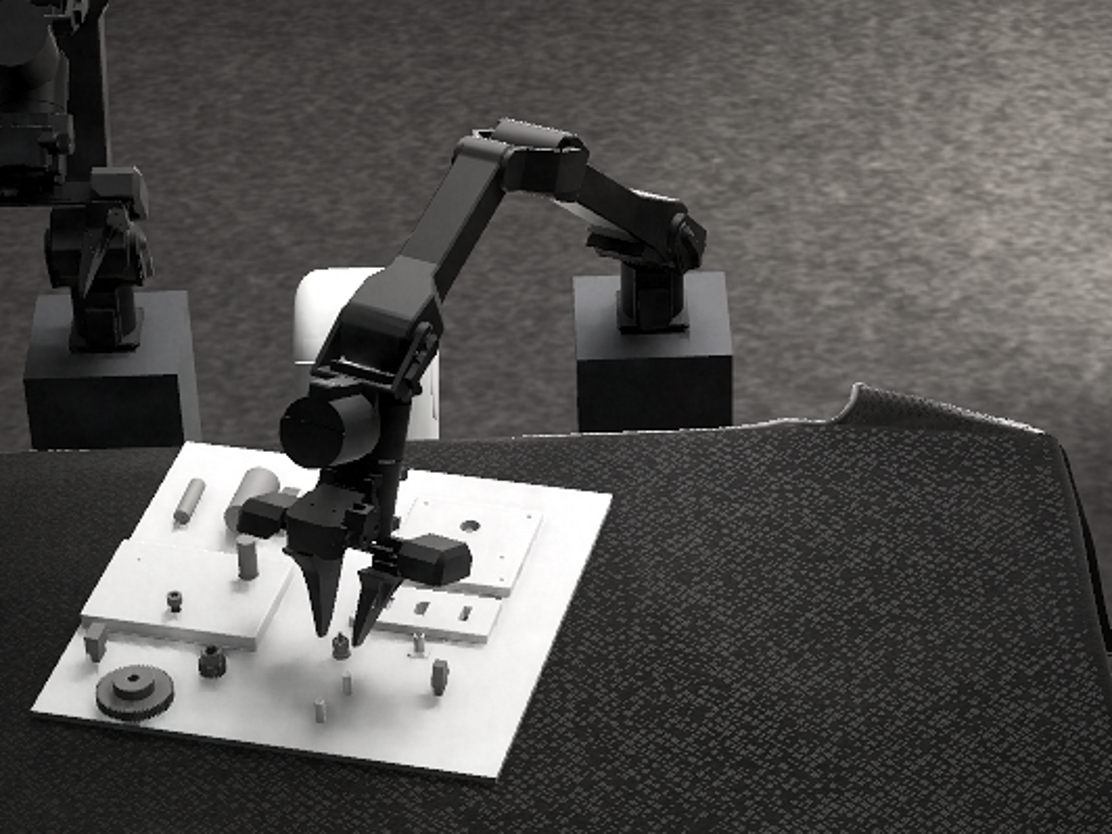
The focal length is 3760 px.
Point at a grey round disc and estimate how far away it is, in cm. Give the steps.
Pixel: (126, 690)
Opposite edges: (96, 693), (175, 693)
Apparent span = 175 - 96 = 79 px
True span ≈ 6.3 cm
Depth = focal length × true span / apparent span = 3760 × 6.3 / 79 = 299.8 cm
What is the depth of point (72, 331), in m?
3.44
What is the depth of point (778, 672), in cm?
299.3
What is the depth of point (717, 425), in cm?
341.7
